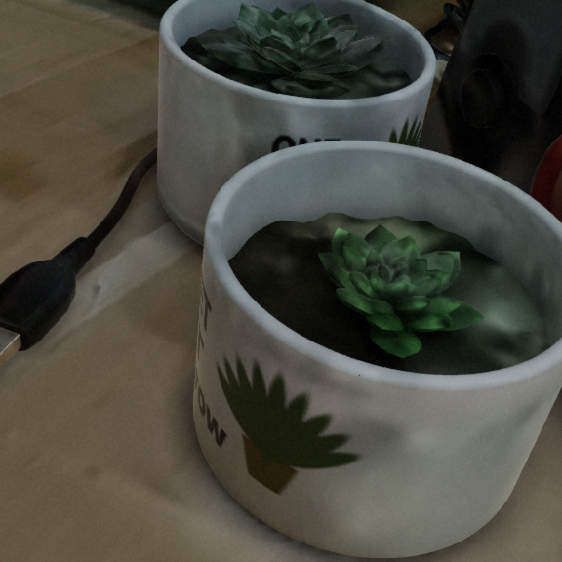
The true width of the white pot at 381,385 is 7 cm.
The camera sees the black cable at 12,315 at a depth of 21 cm.
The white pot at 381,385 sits 14 cm from the camera.
